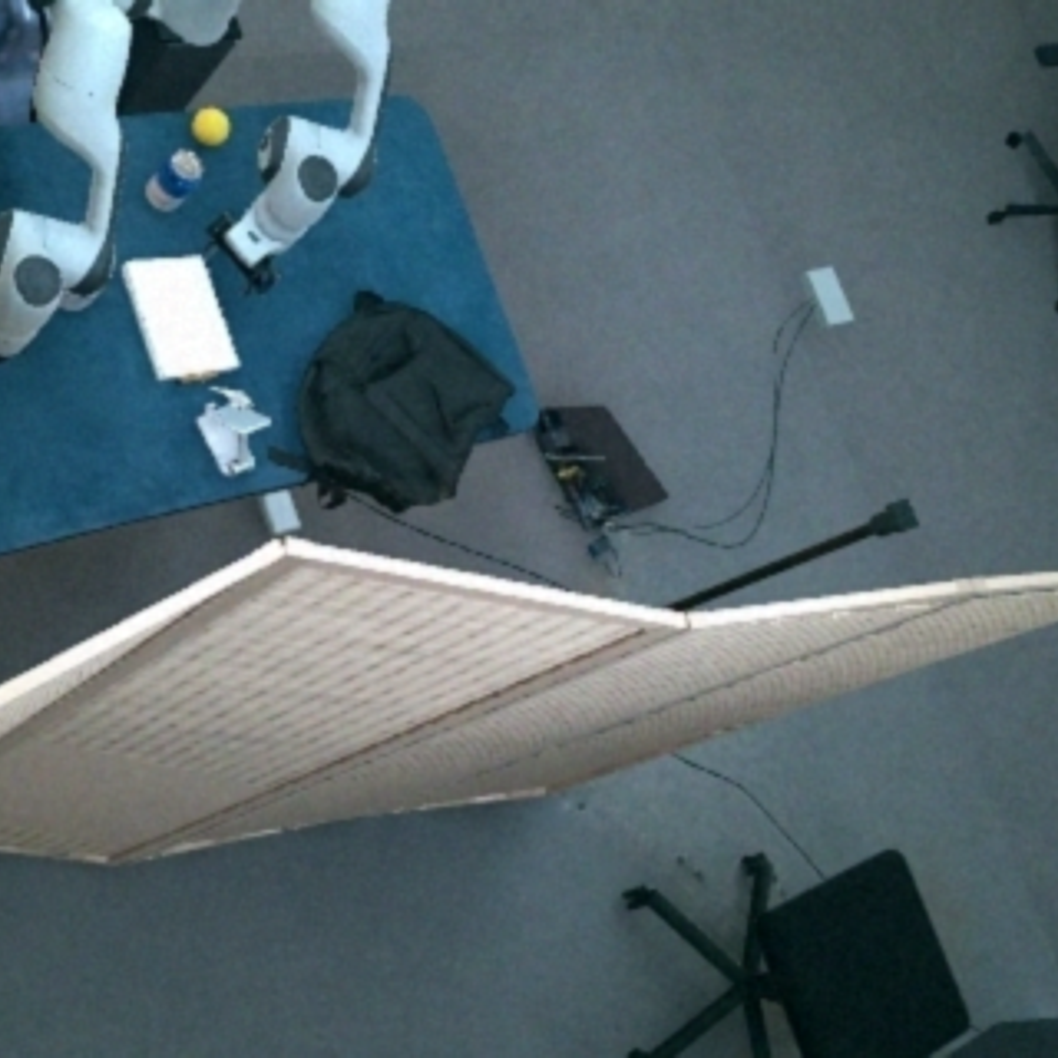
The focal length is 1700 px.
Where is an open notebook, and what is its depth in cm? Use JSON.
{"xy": [173, 295], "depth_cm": 287.6}
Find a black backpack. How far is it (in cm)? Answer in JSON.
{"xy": [428, 405], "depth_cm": 308.0}
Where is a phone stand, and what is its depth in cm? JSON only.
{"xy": [236, 424], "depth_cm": 277.2}
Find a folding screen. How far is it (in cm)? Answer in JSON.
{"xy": [342, 722], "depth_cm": 231.7}
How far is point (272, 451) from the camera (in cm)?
290.0
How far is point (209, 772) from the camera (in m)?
2.587
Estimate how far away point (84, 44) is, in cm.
226.7
